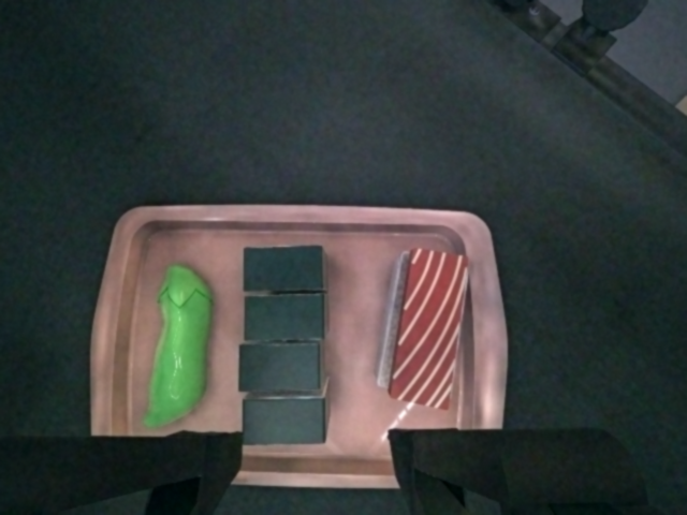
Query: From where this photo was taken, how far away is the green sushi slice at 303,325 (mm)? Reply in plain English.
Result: It's roughly 150 mm from the lens.
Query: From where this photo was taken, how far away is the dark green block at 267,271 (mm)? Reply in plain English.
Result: It's roughly 153 mm from the lens.
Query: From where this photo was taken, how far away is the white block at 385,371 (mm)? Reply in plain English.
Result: It's roughly 162 mm from the lens.
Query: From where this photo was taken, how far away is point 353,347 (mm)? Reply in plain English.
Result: It's roughly 186 mm from the lens.
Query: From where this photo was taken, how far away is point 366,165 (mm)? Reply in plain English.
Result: It's roughly 201 mm from the lens.
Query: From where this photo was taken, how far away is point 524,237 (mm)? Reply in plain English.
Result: It's roughly 194 mm from the lens.
